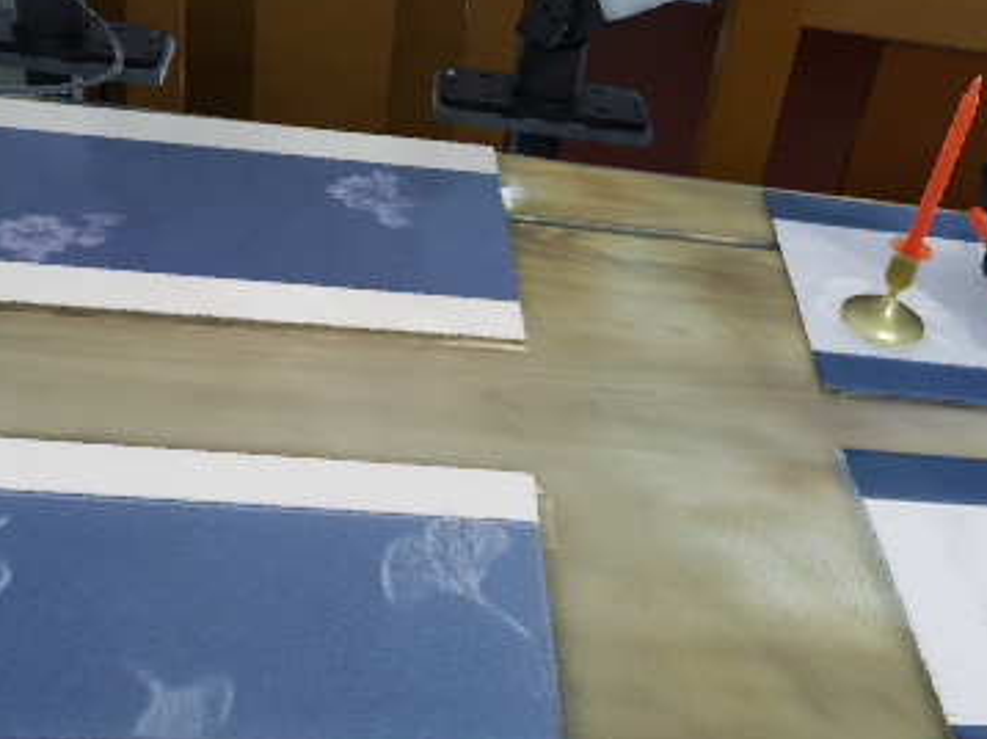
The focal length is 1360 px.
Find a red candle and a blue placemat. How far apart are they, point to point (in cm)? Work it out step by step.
Red candle: pixel (935, 188), depth ≈ 102.7 cm
Blue placemat: pixel (139, 238), depth ≈ 104.7 cm
Difference across the image ≈ 60.7 cm
Depth difference = 104.7 - 102.7 = 2.0 cm
Total distance = √(difference across the image² + depth difference²) = √(60.7² + 2.0²) = 60.7 cm
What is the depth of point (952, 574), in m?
0.897
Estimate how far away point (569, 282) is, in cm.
110.2
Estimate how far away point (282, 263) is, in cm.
105.1
